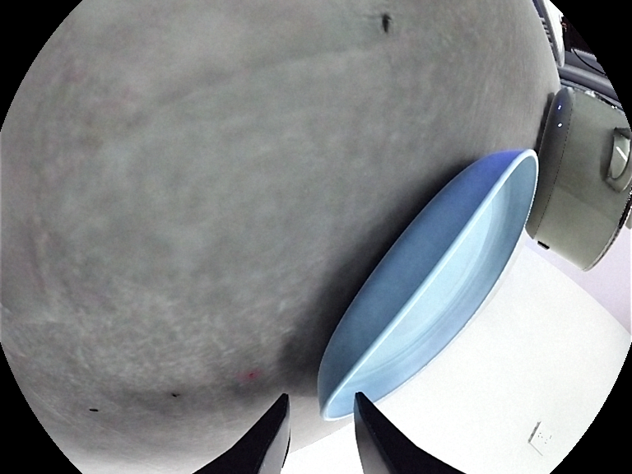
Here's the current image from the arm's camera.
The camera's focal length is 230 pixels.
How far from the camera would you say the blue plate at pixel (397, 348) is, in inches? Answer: 6.3 in from the camera.
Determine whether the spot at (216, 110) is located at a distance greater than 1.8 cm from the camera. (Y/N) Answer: Y.
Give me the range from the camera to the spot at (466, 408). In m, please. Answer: Maybe 0.413 m.
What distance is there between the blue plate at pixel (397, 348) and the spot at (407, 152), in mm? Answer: approx 154 mm
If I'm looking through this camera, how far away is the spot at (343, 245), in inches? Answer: Depth: 2.8 in.
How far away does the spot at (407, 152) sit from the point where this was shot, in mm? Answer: Looks like 65 mm.
